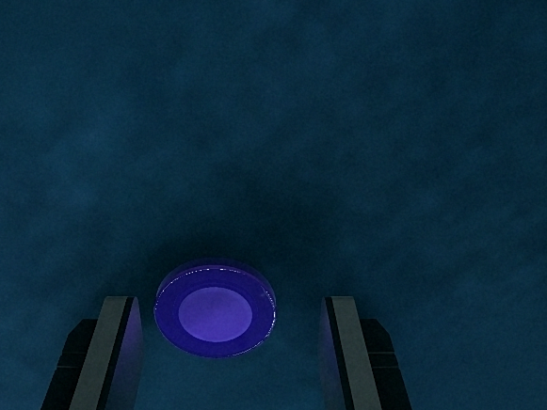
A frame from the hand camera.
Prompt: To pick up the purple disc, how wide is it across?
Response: 1.2 inches.

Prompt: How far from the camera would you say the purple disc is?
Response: 5.7 inches.

